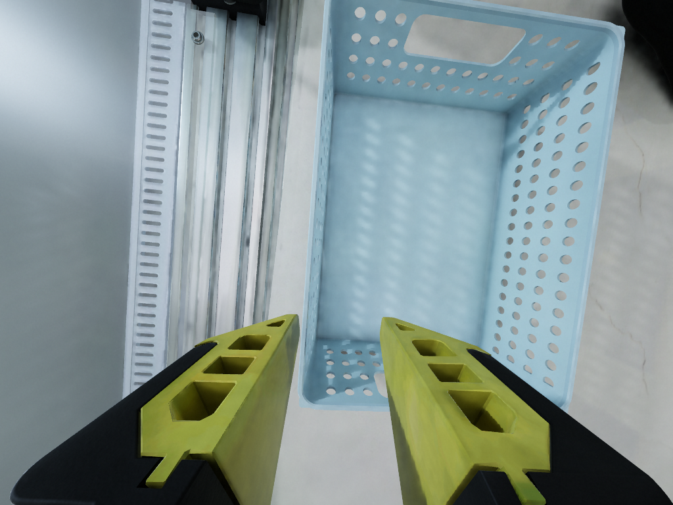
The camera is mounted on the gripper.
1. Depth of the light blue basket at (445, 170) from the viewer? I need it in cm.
The depth is 22.2 cm.
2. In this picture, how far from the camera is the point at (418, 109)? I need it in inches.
It's roughly 8.5 in from the lens.
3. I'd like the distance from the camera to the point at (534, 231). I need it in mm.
Its depth is about 186 mm.
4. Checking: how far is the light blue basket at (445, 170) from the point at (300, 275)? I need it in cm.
20.1 cm or so.
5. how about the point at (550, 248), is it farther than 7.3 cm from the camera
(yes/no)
yes
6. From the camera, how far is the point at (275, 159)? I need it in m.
I'd say 0.220 m.
